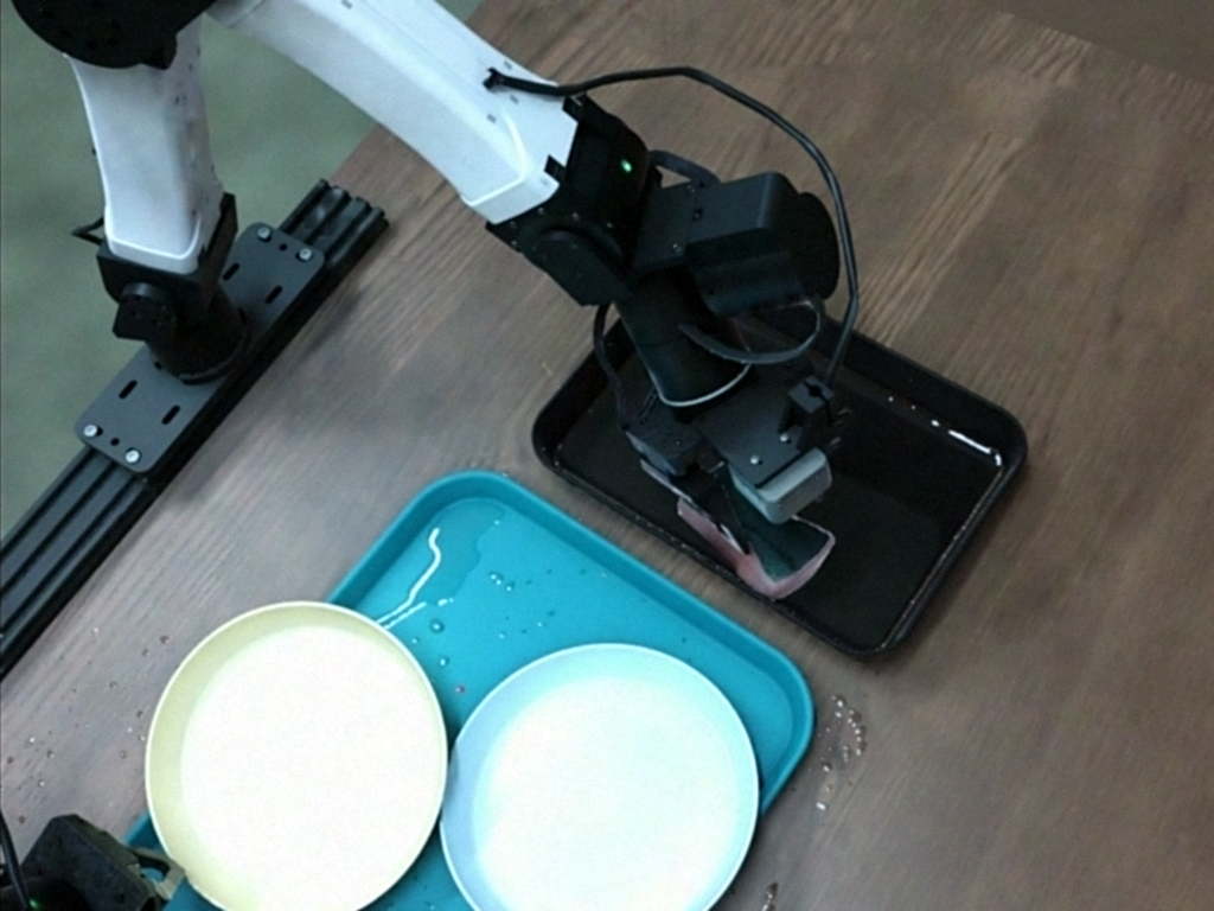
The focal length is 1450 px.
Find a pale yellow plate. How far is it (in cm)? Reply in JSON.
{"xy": [282, 702], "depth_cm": 86.3}
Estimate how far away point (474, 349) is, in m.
1.01
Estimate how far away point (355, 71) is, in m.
0.67
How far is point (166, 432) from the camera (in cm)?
96.1
